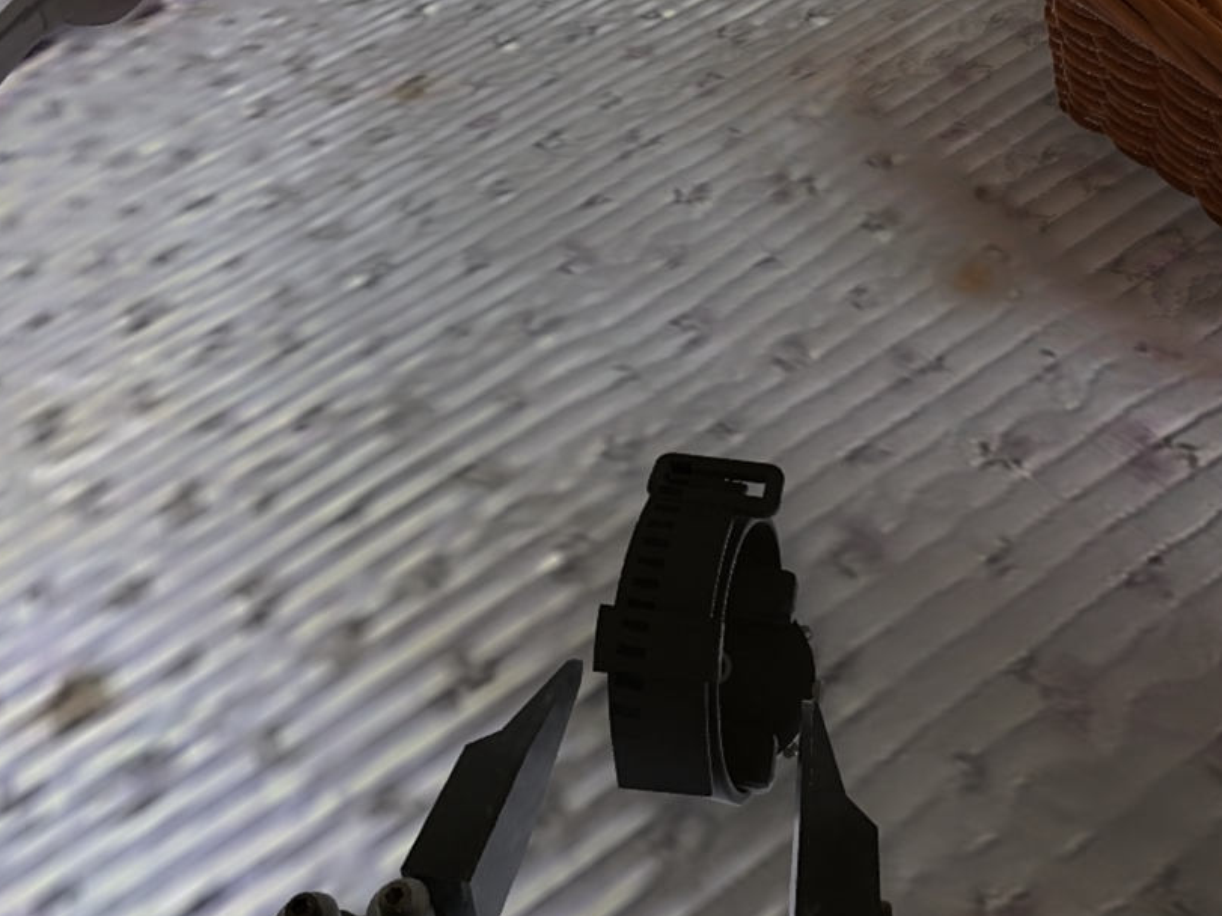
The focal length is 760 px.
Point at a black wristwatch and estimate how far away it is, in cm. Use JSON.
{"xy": [695, 650], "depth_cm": 14.7}
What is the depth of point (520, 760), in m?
0.140
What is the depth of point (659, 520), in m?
0.165
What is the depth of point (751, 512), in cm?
16.5
